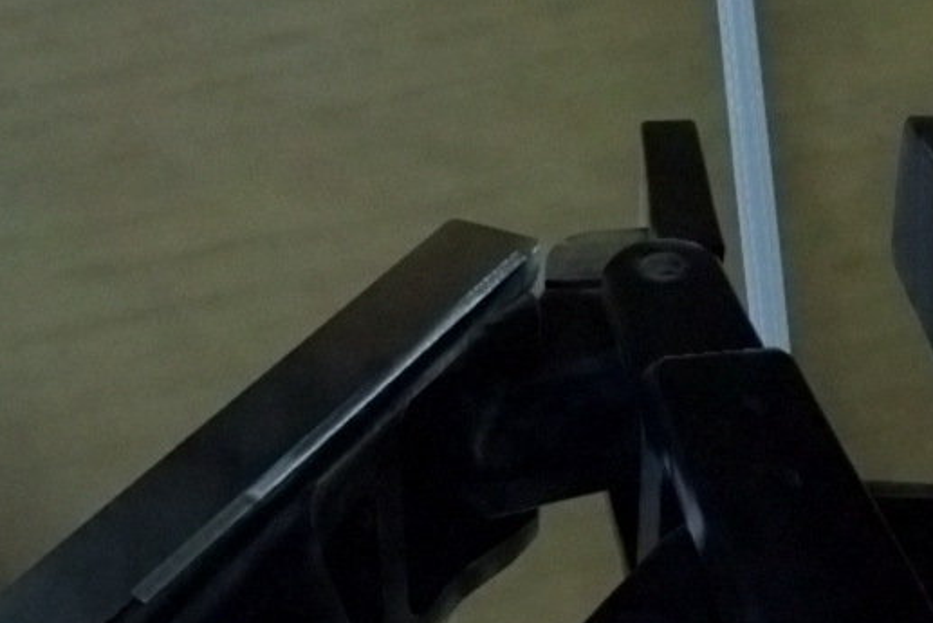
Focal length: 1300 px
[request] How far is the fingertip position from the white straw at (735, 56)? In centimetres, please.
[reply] About 5.7 centimetres straight-line.
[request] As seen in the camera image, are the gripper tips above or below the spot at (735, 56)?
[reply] In the camera image, the gripper tips are below the spot at (735, 56).
